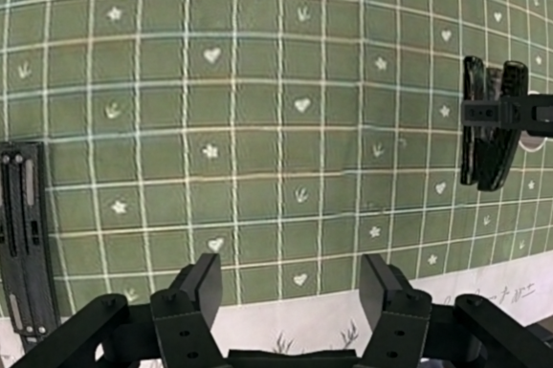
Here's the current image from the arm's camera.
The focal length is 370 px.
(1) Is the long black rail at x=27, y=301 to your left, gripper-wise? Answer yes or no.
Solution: Yes
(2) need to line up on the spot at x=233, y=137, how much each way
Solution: Left 57 millimetres / up 45 millimetres
